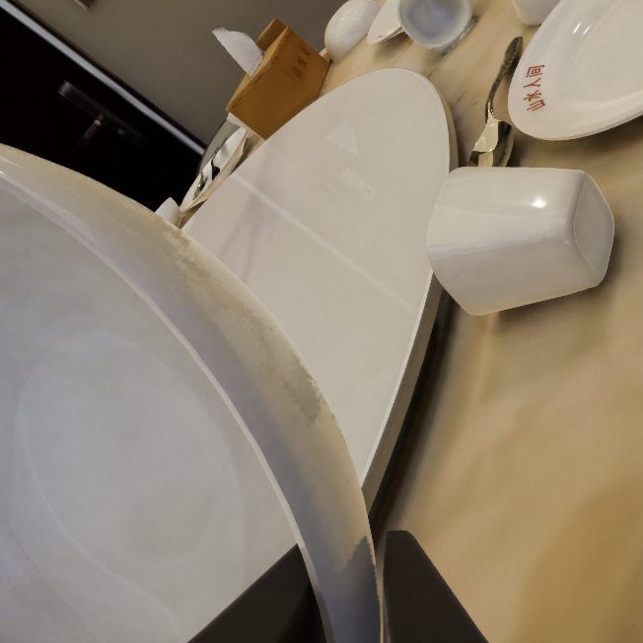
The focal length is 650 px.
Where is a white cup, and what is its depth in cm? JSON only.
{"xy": [521, 250], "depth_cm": 28.1}
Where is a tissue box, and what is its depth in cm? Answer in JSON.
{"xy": [267, 62], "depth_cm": 95.5}
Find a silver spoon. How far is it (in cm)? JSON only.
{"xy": [501, 141], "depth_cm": 44.4}
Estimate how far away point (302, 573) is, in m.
0.06
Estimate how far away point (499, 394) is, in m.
0.30
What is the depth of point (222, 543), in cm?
11.1
